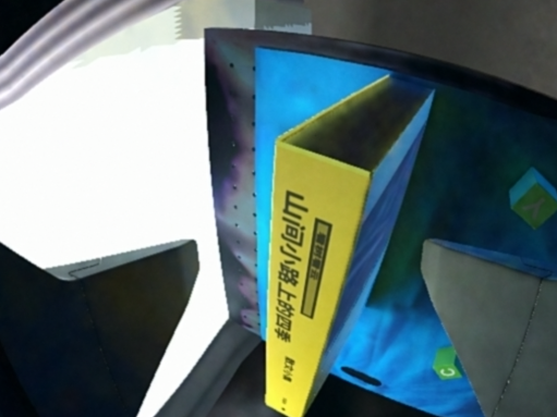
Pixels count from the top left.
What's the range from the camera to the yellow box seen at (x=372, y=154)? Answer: 12.1 cm
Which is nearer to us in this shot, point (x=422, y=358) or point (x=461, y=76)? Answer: point (x=461, y=76)
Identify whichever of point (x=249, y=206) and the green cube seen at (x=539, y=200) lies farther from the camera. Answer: point (x=249, y=206)
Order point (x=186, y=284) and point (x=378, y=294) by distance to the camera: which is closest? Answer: point (x=186, y=284)
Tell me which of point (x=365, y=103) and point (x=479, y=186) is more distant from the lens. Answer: point (x=479, y=186)
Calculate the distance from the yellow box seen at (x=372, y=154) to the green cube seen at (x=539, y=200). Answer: 16.8 cm
